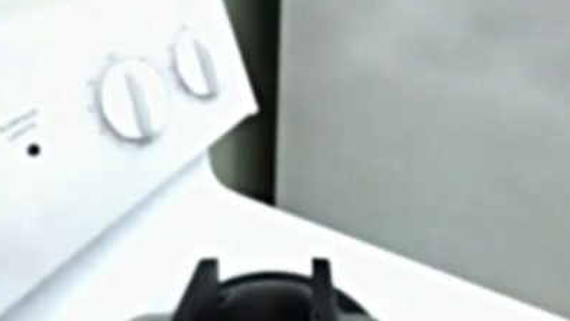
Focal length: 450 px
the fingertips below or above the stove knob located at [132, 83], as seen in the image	below
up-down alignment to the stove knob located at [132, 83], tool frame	5.1 centimeters up
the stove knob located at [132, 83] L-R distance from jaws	9.9 centimeters to the left
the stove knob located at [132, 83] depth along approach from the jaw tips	14.9 centimeters
